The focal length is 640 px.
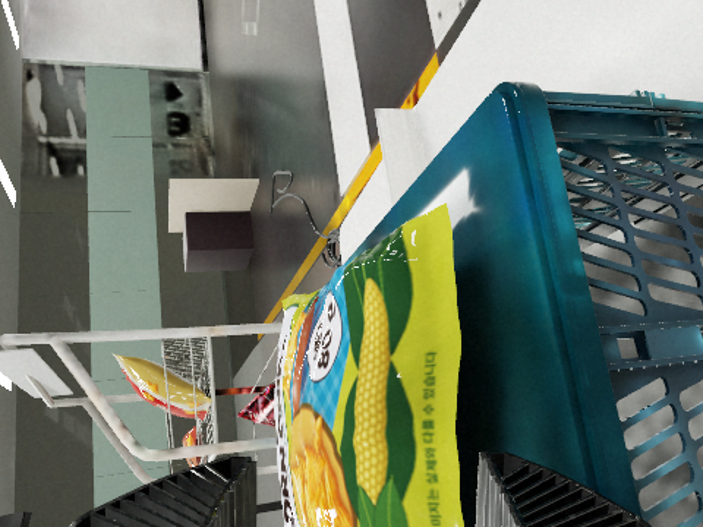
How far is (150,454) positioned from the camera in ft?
4.254

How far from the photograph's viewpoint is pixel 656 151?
244 mm

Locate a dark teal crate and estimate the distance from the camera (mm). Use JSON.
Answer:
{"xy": [510, 401], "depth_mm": 224}

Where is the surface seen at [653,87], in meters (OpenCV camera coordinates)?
(0.180, -0.105, 0.375)

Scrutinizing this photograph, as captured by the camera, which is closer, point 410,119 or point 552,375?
point 552,375

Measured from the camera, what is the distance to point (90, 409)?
6.279ft

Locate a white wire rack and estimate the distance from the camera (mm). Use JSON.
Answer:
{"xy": [30, 362], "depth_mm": 1425}

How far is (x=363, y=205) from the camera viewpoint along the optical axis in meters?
0.910

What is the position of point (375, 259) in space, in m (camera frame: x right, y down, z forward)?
(0.009, -0.001, 0.238)

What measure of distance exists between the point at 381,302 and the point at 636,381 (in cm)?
9.1

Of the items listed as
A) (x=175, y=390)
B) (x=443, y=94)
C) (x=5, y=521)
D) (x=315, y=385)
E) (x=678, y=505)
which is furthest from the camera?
(x=175, y=390)

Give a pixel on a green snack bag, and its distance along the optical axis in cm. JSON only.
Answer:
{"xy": [334, 428], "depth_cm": 24.9}

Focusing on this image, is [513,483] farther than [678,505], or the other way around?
[678,505]

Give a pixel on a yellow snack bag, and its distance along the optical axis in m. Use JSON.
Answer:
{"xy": [144, 369], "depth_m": 1.416}

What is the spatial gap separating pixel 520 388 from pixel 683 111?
0.434 feet

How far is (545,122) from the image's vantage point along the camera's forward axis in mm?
219

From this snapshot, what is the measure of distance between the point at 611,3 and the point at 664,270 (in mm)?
176

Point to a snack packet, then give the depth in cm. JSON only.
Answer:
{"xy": [267, 416], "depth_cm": 191.4}

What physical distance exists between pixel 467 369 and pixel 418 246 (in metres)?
0.057

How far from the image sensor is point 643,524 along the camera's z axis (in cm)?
13.1

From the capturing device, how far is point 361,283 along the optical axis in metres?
0.244

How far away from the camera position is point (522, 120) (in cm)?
21.7
